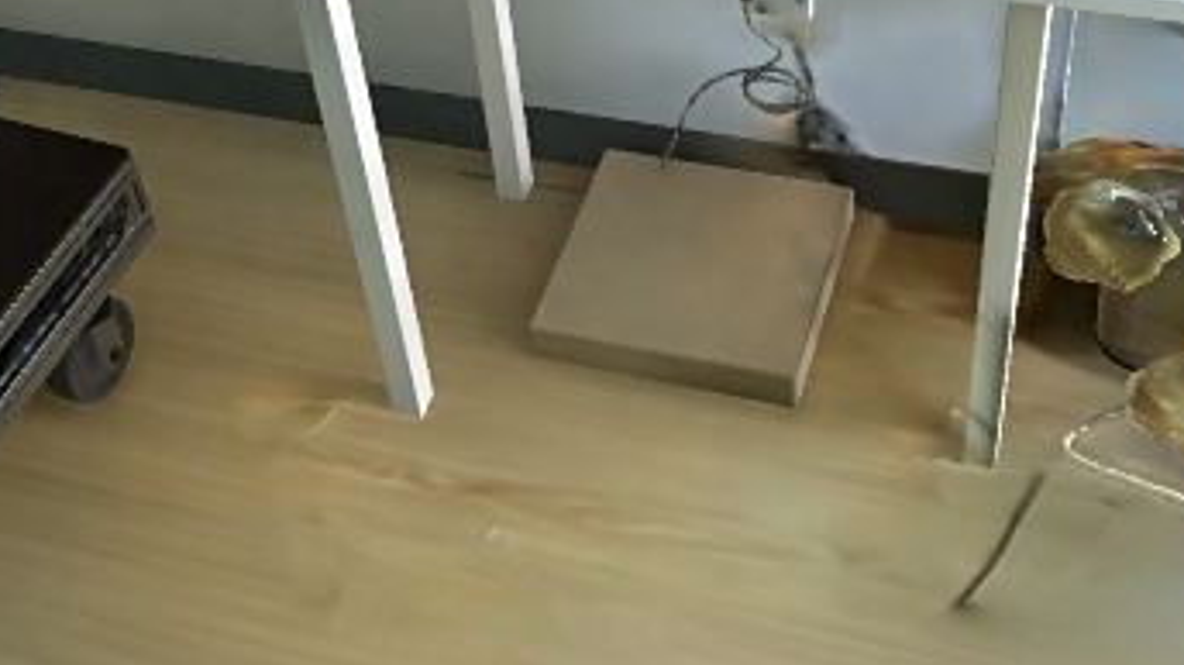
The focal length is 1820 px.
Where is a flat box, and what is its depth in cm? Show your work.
Position in the image: (714, 273)
Edges: (564, 246), (828, 299)
Apparent span = √((828 - 564)² + (299 - 246)²) = 269 px
Actual span ≈ 34.7 cm
Distance from the camera = focal length · actual span / apparent span = 1820 · 34.7 / 269 = 234.8 cm
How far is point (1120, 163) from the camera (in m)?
2.12
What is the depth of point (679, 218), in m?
2.38
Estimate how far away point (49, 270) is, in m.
2.05
